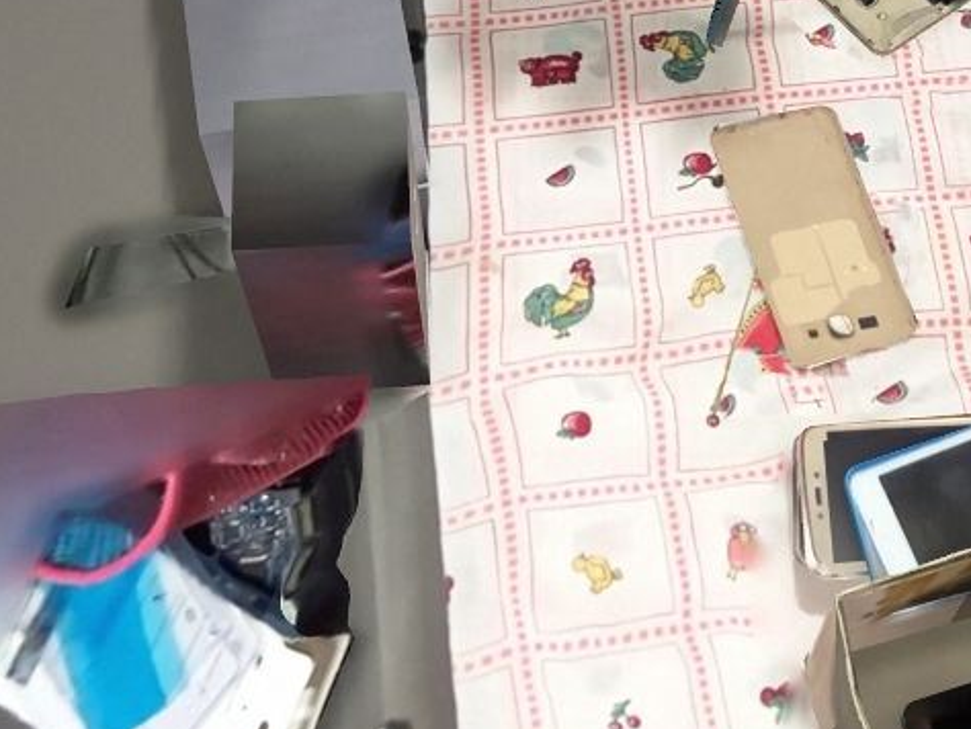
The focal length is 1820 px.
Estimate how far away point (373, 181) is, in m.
0.868
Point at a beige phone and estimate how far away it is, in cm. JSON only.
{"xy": [828, 457], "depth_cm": 92.3}
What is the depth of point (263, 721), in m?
0.892
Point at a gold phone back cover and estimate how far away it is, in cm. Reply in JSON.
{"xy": [838, 308], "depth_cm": 100.7}
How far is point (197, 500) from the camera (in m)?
0.933
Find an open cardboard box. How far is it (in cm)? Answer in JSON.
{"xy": [935, 639], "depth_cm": 91.3}
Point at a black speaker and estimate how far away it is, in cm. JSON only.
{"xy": [291, 193], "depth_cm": 86.7}
